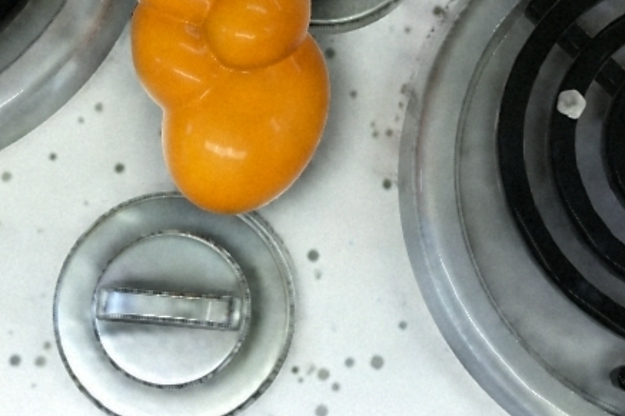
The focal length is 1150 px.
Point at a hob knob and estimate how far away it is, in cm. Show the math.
Location: (148, 310)
Edge pixels: (91, 310), (251, 310)
Size in pixels = 251 - 91 = 160 px
Physical size ~ 3.3 cm
Depth = focal length * physical size / size in pixels = 1150 * 3.3 / 160 = 23.7 cm
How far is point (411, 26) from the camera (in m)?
0.266
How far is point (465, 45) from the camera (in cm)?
25.3
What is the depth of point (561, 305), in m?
0.250
